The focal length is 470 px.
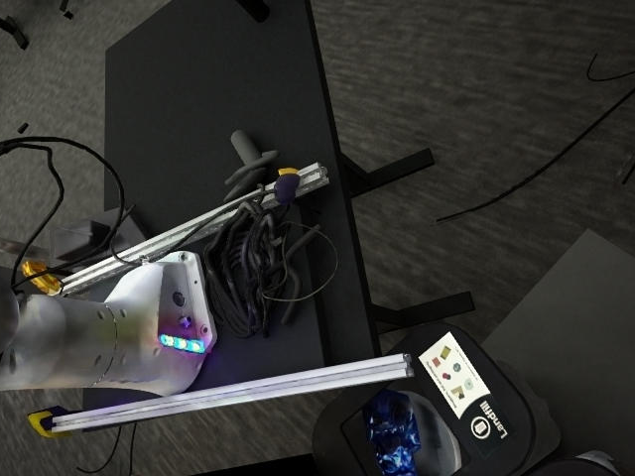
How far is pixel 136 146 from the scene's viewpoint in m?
0.97

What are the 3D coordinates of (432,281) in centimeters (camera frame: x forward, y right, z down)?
(151.1, 36.5, 13.7)

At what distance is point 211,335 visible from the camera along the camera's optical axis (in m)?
0.69

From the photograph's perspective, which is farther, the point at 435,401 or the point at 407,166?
the point at 407,166

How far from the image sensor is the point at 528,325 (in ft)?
4.36

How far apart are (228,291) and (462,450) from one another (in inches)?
27.15

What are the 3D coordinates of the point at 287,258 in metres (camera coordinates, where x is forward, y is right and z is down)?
(0.627, -0.040, 0.027)

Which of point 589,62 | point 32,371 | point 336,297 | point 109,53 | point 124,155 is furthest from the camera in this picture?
point 589,62

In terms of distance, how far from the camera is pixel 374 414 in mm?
1015

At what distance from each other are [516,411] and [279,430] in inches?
41.73

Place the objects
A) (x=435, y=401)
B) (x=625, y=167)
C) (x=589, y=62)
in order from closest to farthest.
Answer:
(x=435, y=401) → (x=625, y=167) → (x=589, y=62)

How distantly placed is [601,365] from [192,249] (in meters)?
1.07

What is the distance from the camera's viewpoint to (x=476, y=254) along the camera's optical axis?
57.34 inches

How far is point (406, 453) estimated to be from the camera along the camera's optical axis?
95.0 centimetres

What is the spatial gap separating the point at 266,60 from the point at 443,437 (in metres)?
0.83

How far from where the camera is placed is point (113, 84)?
1.08 m

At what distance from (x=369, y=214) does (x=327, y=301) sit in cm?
107.8

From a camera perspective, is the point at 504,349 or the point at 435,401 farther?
the point at 504,349

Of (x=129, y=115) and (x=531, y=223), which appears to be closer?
(x=129, y=115)

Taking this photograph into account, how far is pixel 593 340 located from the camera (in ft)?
4.05

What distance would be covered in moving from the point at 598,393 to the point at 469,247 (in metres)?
0.51

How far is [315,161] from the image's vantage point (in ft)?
2.36

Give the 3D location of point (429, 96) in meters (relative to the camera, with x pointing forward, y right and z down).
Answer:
(1.693, 0.398, -0.504)
